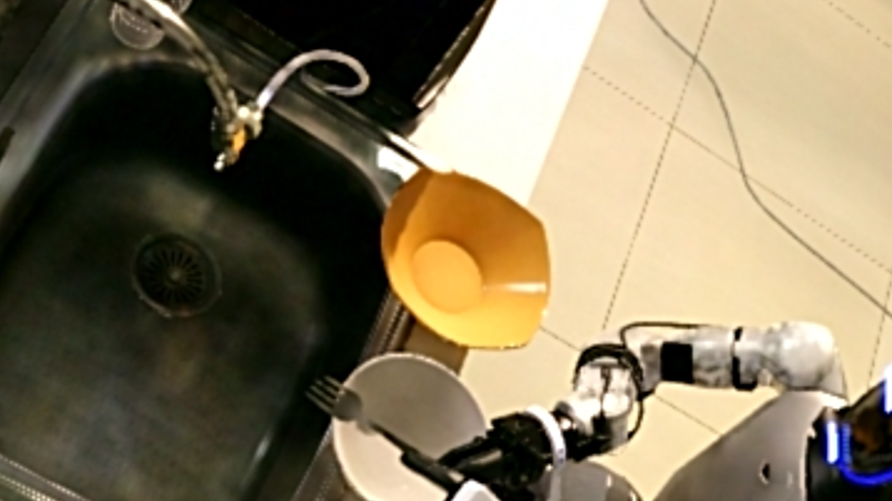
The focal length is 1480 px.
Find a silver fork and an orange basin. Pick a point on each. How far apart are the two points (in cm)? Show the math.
Silver fork: at (347, 402), depth: about 120.9 cm
Orange basin: at (462, 228), depth: about 157.9 cm
Difference in the image plane: about 20.4 cm
Depth difference = 157.9 - 120.9 = 37.0 cm
Distance = sqrt(difference in the image plane^2 + depth difference^2) = sqrt(20.4^2 + 37.0^2) = 42.3 cm
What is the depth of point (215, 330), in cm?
164.8
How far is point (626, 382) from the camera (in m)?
1.39
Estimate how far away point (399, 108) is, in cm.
159.9
